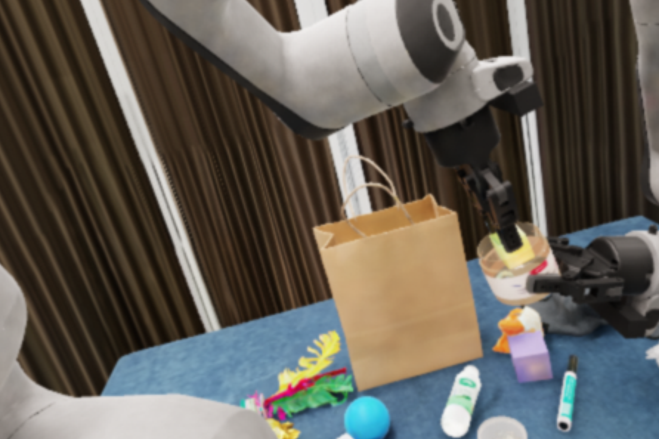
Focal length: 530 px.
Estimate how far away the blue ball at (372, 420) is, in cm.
73.0
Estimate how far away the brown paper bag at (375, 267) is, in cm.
79.3
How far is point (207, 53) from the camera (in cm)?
39.4
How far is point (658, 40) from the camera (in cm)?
52.1
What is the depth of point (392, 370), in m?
0.846
